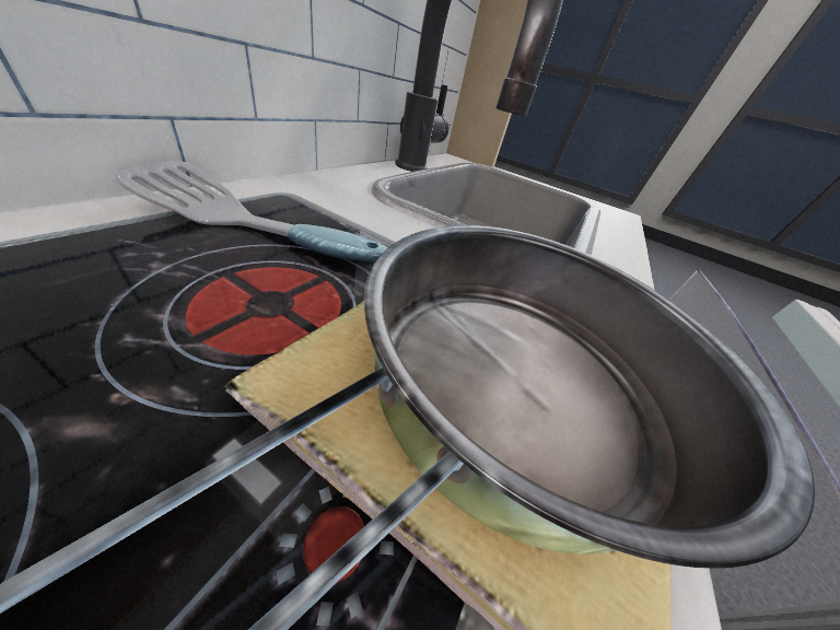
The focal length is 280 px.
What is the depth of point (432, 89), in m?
0.272
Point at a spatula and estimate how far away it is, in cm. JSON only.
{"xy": [216, 211], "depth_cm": 14.4}
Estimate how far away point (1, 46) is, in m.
0.106
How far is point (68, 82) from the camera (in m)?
0.122
